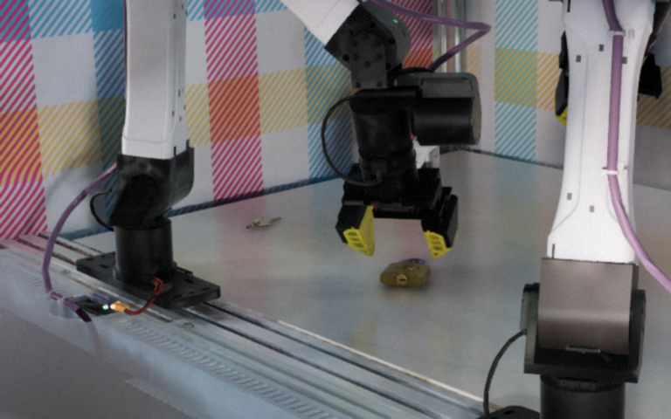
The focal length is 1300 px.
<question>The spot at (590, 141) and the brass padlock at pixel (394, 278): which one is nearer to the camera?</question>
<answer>the spot at (590, 141)</answer>
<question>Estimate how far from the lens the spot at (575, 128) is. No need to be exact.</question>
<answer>0.9 m</answer>
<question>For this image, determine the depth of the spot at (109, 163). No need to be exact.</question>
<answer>1.7 m</answer>
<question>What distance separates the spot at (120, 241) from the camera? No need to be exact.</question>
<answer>1.4 m</answer>
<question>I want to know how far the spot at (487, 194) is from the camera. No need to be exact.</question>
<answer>1.8 m</answer>
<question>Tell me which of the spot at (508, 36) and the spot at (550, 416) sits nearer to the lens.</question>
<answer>the spot at (550, 416)</answer>
